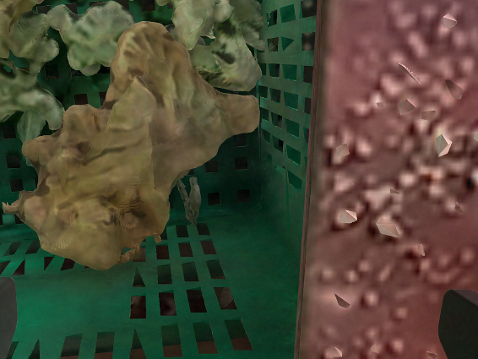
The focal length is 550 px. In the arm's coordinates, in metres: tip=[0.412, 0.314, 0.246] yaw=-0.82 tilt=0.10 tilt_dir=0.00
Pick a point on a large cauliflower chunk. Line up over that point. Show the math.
Large cauliflower chunk: pixel (158, 116)
Spot straight below the gripper: (173, 134)
Offset right in the image ≈ -0.010 m
Offset up in the image ≈ 0.012 m
Image right, in the arm's axes = (cos(yaw), sin(yaw)) = (cos(-0.82), sin(-0.82)) = (0.682, -0.731)
Image up, in the arm's axes = (-sin(yaw), cos(yaw)) = (0.731, 0.682)
Move = offset right × image right + offset up × image up = -0.010 × (0.682, -0.731) + 0.012 × (0.731, 0.682) = (0.002, 0.015) m
Target = tip + move = (0.412, 0.314) + (0.002, 0.015) = (0.414, 0.329) m
Length of the move = √(0.002² + 0.015²) = 0.015 m
Lined up to begin with (within 0.02 m)? 0.015 < 0.02, so yes
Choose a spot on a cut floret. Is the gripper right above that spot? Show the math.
Cut floret: pixel (97, 37)
Spot straight below the gripper: (173, 134)
Offset right in the image ≈ -0.052 m
Offset up in the image ≈ 0.061 m
Image right, in the arm's axes = (cos(yaw), sin(yaw)) = (cos(-0.82), sin(-0.82)) = (0.682, -0.731)
Image up, in the arm's axes = (-sin(yaw), cos(yaw)) = (0.731, 0.682)
Move = offset right × image right + offset up × image up = -0.052 × (0.682, -0.731) + 0.061 × (0.731, 0.682) = (0.009, 0.080) m
Target = tip + move = (0.412, 0.314) + (0.009, 0.080) = (0.421, 0.394) m
Length of the move = √(0.009² + 0.080²) = 0.081 m
Lined up (within 0.02 m)? 0.081 ≥ 0.02, so no
